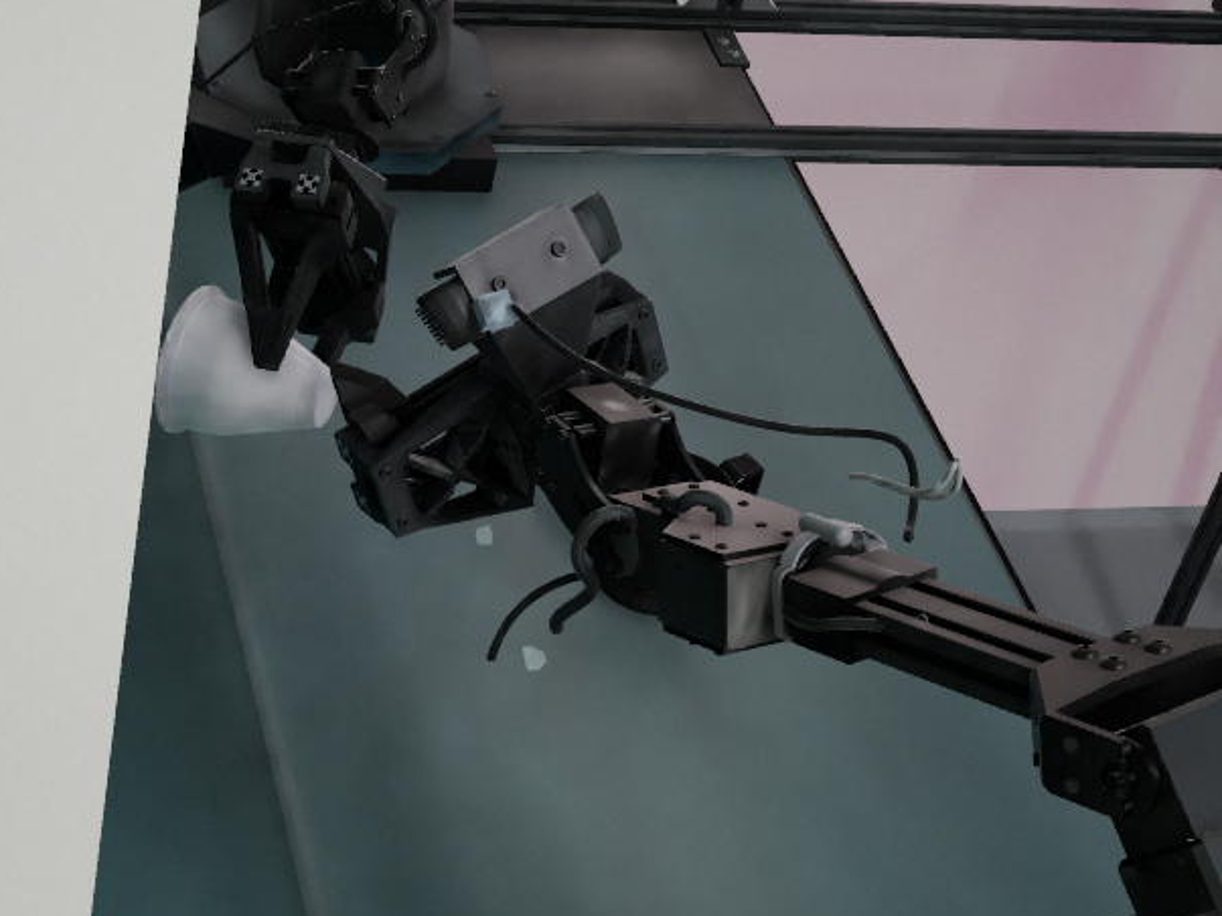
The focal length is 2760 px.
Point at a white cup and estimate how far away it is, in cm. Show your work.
Position in the image: (221, 375)
Endpoints: (164, 339), (294, 429)
Apparent size = √((294 − 164)² + (429 − 339)²) = 158 px
Real size ≈ 8.1 cm
Distance from the camera = focal length × real size / apparent size = 2760 × 8.1 / 158 = 141.5 cm
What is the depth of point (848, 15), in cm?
210.4
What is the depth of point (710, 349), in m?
1.775
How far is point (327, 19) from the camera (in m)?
1.498
